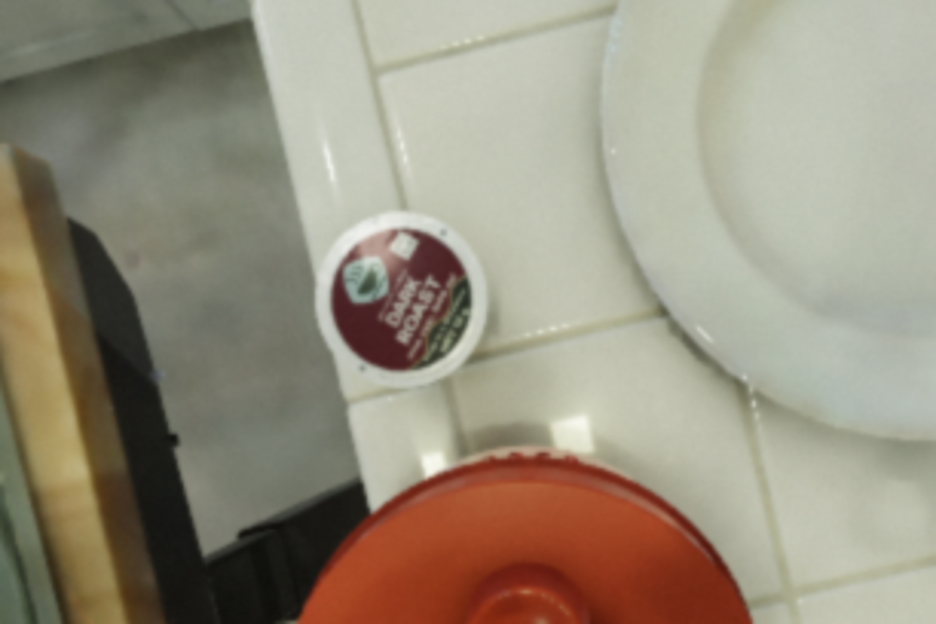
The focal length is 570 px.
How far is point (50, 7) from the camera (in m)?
0.913
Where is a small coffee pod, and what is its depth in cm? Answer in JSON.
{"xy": [417, 331], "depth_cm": 16.5}
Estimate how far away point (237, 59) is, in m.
1.147
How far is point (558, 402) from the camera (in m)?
0.211
